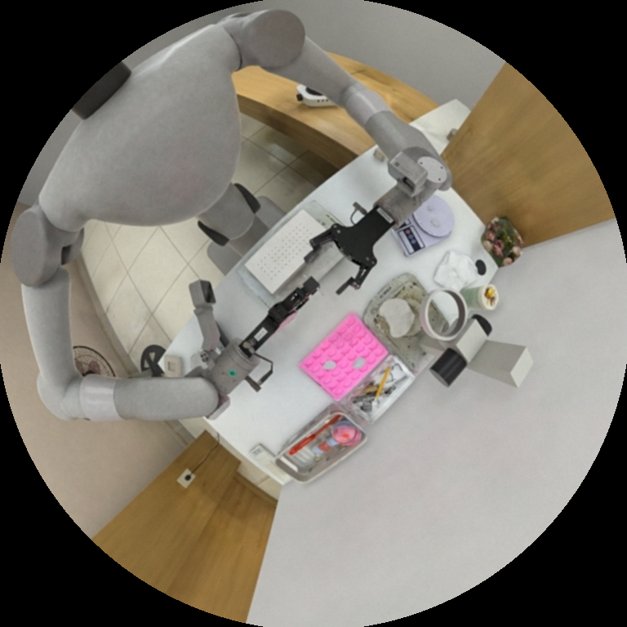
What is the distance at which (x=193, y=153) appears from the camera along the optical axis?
19.5 centimetres

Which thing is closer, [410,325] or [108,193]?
[108,193]

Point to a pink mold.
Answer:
(343, 351)

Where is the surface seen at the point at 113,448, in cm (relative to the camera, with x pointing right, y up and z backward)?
(-120.1, -81.0, -72.8)

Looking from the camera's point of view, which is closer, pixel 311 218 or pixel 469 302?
pixel 311 218

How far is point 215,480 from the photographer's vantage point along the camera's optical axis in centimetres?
103.3

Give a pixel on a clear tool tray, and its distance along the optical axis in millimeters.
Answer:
(393, 377), 562 millimeters

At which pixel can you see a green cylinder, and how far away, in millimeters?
(486,300), 437 millimeters

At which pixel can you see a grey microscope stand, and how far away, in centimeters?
[504,359], 22.7 centimeters

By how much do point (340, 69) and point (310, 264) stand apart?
457 mm

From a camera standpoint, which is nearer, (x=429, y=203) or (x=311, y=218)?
(x=311, y=218)

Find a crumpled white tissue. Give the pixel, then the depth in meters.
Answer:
(455, 270), 0.542 meters

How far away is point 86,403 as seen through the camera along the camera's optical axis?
0.203 metres

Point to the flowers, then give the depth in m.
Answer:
(498, 236), 0.440 m

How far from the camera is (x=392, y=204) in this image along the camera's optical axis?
29.4cm

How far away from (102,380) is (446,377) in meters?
0.596

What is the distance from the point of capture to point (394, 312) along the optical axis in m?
0.539

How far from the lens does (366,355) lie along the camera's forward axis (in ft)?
1.832

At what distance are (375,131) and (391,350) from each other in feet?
1.714

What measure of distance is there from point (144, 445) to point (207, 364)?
4.576 ft

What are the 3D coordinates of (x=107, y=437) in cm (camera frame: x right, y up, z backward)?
(-125.8, -75.5, -74.8)

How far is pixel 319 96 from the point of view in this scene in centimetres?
51.8

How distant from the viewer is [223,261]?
1082 millimetres
